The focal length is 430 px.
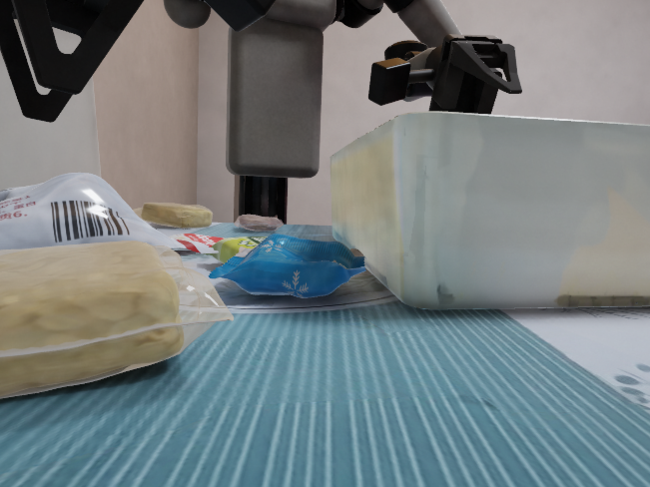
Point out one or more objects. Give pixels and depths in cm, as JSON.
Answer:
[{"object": "yellow pastry packet", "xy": [30, 320], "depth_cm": 11.1}, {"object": "blue packet", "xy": [268, 267], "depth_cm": 20.5}]

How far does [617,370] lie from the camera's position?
0.13m

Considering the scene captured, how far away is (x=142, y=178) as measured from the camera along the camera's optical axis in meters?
1.57

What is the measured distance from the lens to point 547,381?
12.5cm

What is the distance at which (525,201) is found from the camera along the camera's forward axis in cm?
18.9

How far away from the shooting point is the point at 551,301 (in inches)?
7.90

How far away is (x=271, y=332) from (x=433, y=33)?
30.58 inches

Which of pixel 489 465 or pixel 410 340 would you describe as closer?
pixel 489 465

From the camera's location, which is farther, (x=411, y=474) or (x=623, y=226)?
(x=623, y=226)

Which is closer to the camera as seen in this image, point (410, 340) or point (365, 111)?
point (410, 340)

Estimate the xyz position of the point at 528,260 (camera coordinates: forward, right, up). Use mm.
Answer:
(195, 95, -8)

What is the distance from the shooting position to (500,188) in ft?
0.61

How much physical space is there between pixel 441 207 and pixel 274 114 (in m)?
0.65

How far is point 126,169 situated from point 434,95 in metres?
1.23

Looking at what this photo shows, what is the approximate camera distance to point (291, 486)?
0.08 m

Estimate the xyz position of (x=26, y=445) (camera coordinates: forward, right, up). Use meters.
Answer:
(0.097, -0.060, -0.041)

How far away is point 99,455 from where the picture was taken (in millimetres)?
93

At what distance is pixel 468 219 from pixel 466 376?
3.19 inches
